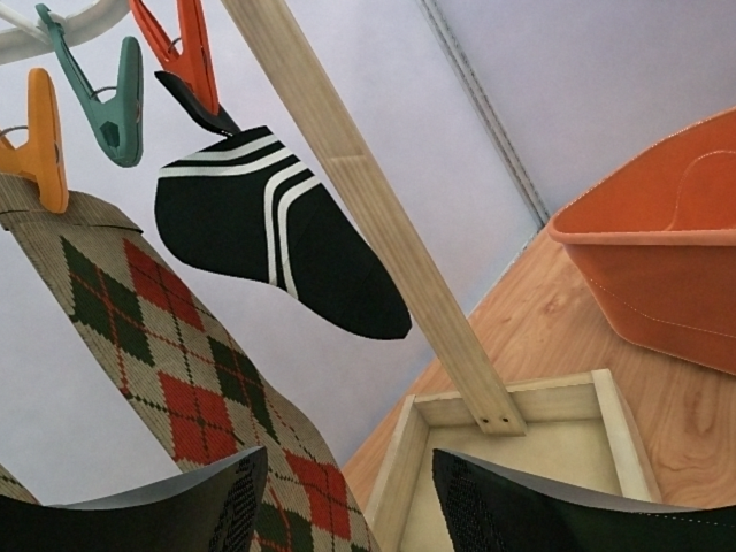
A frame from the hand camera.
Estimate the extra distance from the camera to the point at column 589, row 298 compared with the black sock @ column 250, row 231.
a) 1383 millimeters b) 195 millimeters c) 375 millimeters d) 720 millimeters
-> c) 375 millimeters
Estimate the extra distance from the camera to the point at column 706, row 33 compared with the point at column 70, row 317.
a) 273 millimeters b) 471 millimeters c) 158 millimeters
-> b) 471 millimeters
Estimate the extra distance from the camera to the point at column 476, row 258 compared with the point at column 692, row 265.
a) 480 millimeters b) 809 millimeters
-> a) 480 millimeters
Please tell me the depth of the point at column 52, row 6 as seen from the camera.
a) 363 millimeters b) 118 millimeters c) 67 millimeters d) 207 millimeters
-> a) 363 millimeters
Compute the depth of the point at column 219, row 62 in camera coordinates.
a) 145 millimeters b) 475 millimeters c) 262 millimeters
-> b) 475 millimeters
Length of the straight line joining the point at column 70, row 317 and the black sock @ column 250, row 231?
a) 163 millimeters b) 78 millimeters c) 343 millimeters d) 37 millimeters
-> b) 78 millimeters
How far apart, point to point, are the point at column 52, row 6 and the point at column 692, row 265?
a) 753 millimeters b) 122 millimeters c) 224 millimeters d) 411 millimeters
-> a) 753 millimeters
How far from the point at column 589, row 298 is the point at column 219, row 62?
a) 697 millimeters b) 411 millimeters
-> a) 697 millimeters
